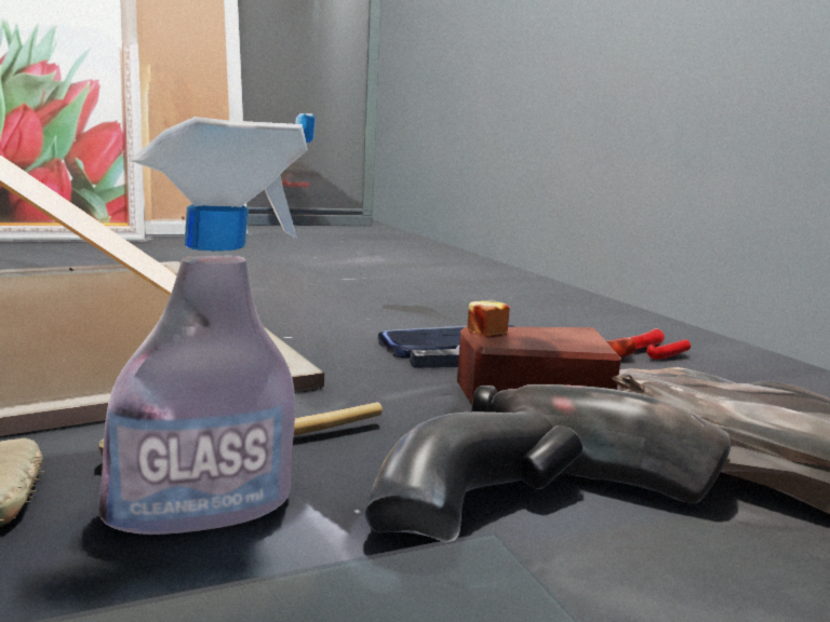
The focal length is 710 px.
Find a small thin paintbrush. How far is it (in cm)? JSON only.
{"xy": [330, 422], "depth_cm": 47.3}
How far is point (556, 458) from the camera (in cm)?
39.9
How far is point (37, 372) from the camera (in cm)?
53.8
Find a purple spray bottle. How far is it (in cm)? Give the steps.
Pixel: (192, 394)
Edges: (192, 531), (210, 254)
Apparent size = sqrt((210 - 192)^2 + (531 - 254)^2) = 278 px
Physical size ≈ 14.1 cm
Depth = focal length * physical size / apparent size = 710 * 14.1 / 278 = 36.0 cm
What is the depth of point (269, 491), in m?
0.375
